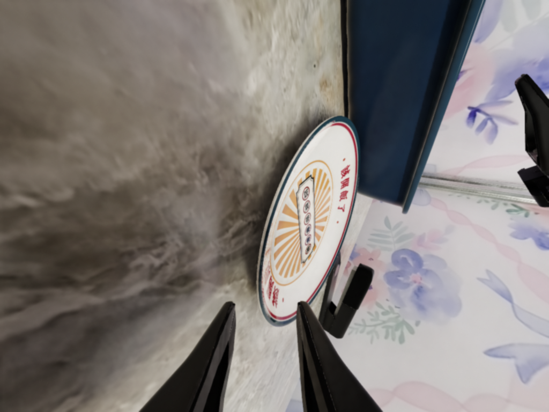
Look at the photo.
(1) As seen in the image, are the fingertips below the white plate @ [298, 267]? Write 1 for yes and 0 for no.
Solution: 1
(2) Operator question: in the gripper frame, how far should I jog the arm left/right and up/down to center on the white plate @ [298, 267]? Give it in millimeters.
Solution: right: 28 mm and down: 43 mm
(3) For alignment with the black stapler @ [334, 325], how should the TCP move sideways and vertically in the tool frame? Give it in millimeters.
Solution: right: 109 mm and down: 235 mm
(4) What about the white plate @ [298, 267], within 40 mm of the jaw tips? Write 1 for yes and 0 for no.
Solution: 0
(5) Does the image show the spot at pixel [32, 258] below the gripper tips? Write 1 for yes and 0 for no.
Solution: 0
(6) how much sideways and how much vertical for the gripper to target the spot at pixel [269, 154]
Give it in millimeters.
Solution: right: 1 mm and up: 68 mm
